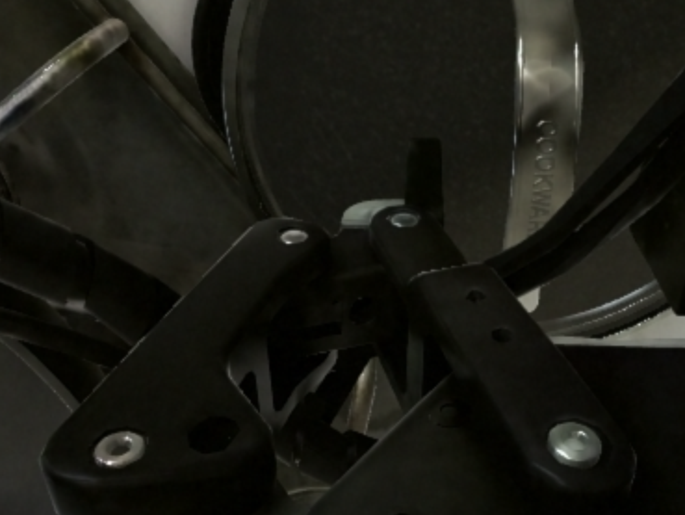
(1) Find how much deeper pixel (88, 274) is than pixel (316, 508) in this image. [centimeters]
Solution: 5.1
(2) which is deeper pixel (375, 272) or pixel (130, 411)
Solution: pixel (375, 272)
(3) Where along the depth axis is pixel (162, 497), counting from the camera, in centimeters?
Solution: 7.8
(4) Identify whichever of pixel (266, 506) and pixel (362, 322) lies farther from the camera.
Solution: pixel (362, 322)
